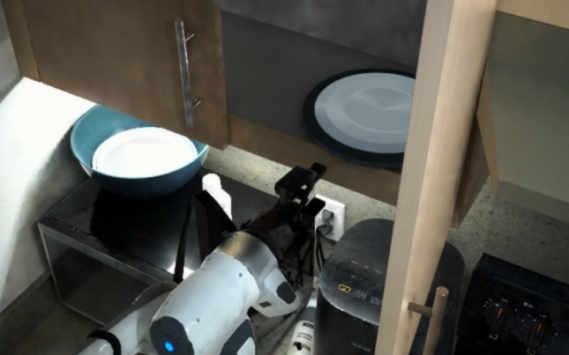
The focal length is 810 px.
**Determine the distance from the teal bowl at <108, 123> to the surface at <304, 81>.**
0.58 metres

**How far is the open cabinet door at <452, 47> from the surface at <327, 31>?**
0.89 metres

**I'd like to know how much farther the surface at <101, 153> is than the surface at <327, 31> from where the camera is.**
0.27 metres

**Of the two, the open cabinet door at <452, 47> and the teal bowl at <108, 123>, which is closest to the camera?**
the open cabinet door

**camera to the surface at <304, 81> distance pls**
1.40 metres

